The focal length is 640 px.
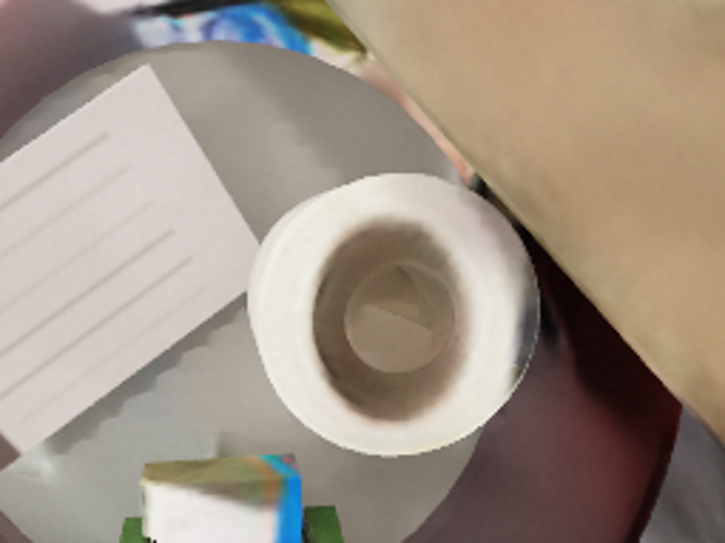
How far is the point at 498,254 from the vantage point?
0.443 feet

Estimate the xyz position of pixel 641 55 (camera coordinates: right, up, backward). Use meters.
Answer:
(0.041, 0.032, -0.113)

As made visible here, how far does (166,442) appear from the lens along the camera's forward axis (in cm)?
17.3

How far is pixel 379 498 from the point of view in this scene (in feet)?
0.620

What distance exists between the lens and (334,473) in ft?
0.604

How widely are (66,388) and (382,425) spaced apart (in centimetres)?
7.9

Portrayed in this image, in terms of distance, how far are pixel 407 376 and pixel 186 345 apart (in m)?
0.072

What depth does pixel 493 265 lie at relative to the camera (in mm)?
135

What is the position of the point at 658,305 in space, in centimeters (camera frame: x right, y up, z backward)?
(4.8, -0.7, -12.0)

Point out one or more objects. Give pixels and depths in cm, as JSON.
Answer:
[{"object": "white rectangular block", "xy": [103, 260], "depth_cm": 14.6}, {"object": "white hollow cylinder", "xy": [368, 268], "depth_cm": 12.9}]

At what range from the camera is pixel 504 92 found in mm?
114

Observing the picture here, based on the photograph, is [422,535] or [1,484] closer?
[1,484]

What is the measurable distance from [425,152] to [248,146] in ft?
0.168

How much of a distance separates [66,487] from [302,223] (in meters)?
0.112

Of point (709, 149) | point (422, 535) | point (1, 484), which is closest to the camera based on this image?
point (709, 149)

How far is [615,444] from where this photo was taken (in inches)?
6.42

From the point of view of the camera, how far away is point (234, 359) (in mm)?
177
